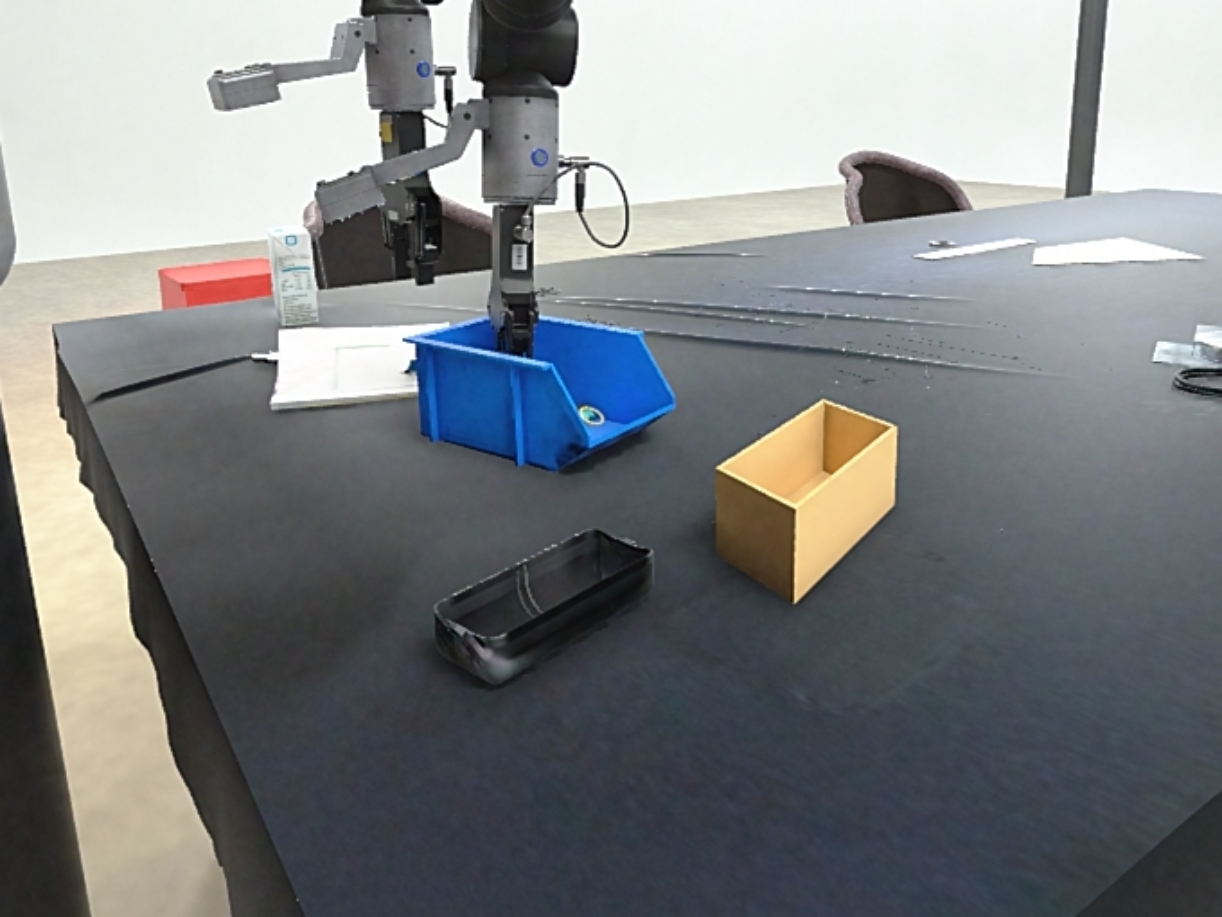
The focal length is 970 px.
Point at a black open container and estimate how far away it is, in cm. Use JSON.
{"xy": [538, 608], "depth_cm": 48.0}
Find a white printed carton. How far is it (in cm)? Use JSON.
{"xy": [295, 241], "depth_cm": 108.6}
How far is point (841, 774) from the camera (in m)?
0.37
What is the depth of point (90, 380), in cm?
90.1
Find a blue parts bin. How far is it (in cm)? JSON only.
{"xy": [466, 383], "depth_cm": 70.0}
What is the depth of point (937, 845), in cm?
33.3
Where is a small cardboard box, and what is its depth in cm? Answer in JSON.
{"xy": [798, 520], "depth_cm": 48.3}
